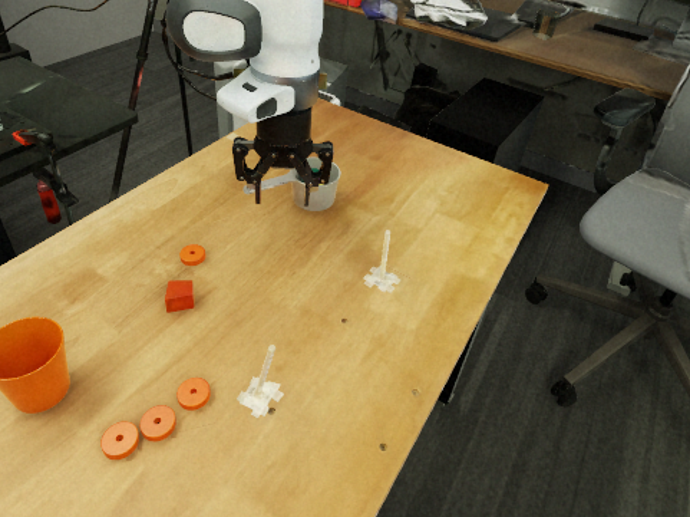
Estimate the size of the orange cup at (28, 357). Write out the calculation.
Physical span ≈ 10.1 cm
Opposite edges: (0, 328), (65, 394)
Apparent span = √((65 - 0)² + (394 - 328)²) = 93 px
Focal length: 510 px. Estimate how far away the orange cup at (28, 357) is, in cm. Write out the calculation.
Distance = focal length · physical span / apparent span = 510 · 10.1 / 93 = 55.4 cm
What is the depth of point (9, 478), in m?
0.51
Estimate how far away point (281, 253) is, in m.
0.80
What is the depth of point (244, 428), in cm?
57.2
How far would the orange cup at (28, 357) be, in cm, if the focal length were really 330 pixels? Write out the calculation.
Distance = focal length · physical span / apparent span = 330 · 10.1 / 93 = 35.8 cm
